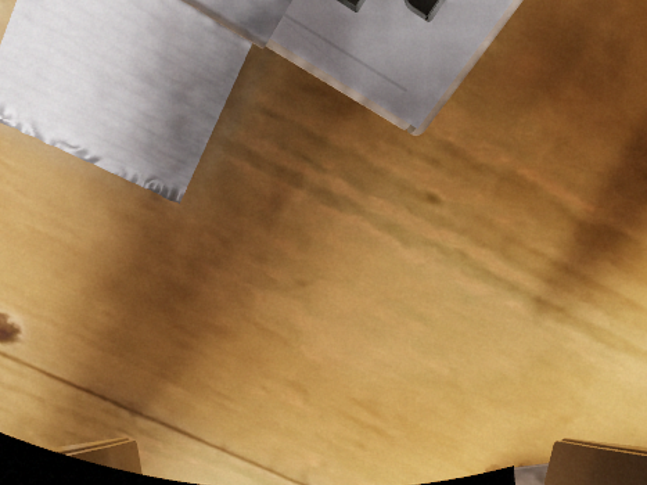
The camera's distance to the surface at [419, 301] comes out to 0.170 meters.
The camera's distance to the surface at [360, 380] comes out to 0.181 meters.
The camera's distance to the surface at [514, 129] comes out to 0.149 meters.
